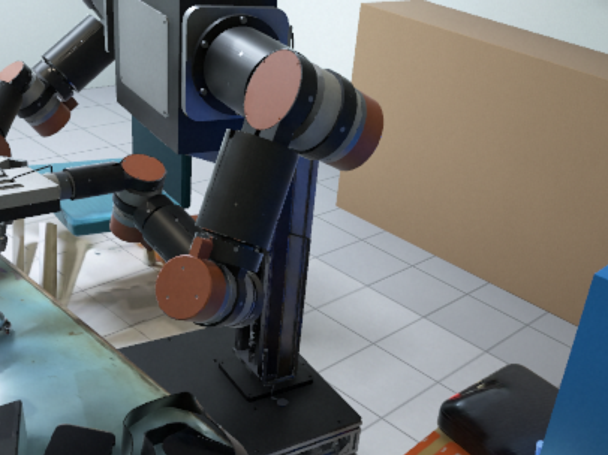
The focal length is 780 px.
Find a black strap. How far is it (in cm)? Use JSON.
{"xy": [189, 448], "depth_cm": 98.8}
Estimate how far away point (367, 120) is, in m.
1.15
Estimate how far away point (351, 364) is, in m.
2.74
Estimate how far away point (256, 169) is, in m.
1.06
